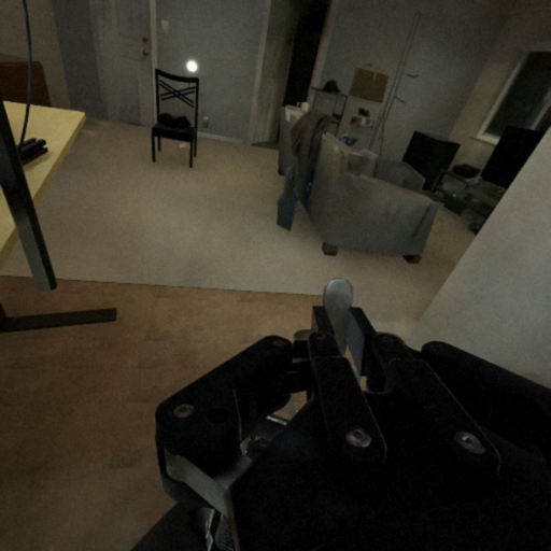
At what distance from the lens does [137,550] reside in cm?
28.1

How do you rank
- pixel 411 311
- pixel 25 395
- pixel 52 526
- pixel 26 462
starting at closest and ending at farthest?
pixel 52 526 → pixel 26 462 → pixel 25 395 → pixel 411 311

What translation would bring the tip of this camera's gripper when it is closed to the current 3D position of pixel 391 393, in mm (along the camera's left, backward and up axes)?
(-3, 75, -11)

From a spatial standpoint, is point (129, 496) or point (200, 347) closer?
point (129, 496)

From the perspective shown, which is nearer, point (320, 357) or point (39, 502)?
point (320, 357)

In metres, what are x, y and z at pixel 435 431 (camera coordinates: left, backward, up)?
(-0.039, -0.071, -0.038)

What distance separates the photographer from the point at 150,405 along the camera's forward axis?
43.69 inches

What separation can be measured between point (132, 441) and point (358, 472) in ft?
3.906

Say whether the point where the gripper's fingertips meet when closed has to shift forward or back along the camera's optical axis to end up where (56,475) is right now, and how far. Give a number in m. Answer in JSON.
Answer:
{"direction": "forward", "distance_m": 0.717}

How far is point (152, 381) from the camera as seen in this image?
3.897 feet

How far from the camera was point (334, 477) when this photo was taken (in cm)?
6.4

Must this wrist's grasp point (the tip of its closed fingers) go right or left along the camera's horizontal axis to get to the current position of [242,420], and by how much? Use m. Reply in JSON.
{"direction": "left", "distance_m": 0.046}

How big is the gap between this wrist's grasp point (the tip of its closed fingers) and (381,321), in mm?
1762

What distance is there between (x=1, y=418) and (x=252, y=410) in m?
1.339

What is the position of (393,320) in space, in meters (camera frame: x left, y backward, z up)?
(-0.743, -1.829, -0.282)

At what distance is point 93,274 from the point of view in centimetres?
162.1

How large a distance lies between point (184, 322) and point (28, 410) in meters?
0.655

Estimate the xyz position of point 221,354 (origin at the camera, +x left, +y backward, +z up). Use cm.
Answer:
(25.5, -136.1, -37.1)

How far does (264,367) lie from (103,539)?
108.2 centimetres

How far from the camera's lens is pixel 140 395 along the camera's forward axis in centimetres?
113.2

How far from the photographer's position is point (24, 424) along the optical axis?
0.976 metres

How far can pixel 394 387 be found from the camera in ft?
0.320

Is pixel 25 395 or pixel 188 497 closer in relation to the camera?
pixel 188 497

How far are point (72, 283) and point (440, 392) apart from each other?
72.41 inches

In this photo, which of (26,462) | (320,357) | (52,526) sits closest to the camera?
(320,357)

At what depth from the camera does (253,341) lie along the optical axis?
1.463 metres

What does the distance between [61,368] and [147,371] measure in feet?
1.063
